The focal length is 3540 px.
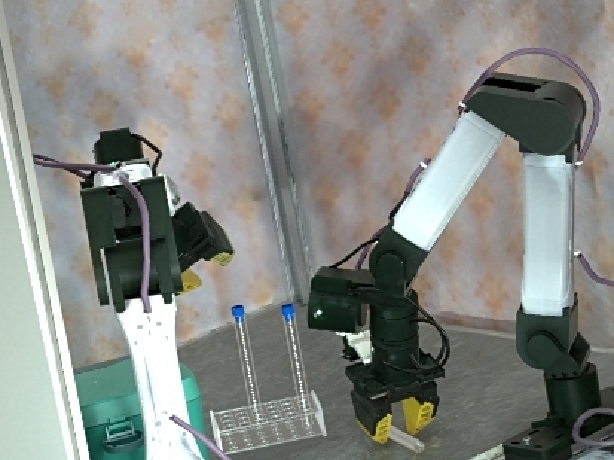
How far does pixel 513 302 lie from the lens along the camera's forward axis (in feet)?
15.16

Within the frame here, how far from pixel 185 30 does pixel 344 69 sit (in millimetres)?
218

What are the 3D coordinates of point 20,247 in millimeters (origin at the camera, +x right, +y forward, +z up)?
(-258, 3192, -16)

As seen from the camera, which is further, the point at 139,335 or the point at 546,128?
the point at 546,128

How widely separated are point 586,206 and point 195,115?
1.936ft

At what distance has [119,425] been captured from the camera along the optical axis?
4058 mm

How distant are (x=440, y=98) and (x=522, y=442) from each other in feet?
2.17

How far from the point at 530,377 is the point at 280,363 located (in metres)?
0.38

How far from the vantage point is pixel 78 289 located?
182.01 inches

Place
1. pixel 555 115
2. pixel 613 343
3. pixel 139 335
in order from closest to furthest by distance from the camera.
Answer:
1. pixel 139 335
2. pixel 555 115
3. pixel 613 343

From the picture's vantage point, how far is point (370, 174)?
4738mm

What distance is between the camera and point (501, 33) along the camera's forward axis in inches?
176.04

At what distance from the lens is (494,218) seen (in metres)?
4.59

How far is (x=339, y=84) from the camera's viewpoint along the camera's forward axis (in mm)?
4731

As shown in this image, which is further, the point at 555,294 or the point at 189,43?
the point at 189,43

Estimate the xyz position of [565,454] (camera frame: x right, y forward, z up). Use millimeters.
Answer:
(297, 4066, -258)

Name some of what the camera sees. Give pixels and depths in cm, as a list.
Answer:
- clear test tube rack [317, 426]: 430.8 cm

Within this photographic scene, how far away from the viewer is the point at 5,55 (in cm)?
316.6
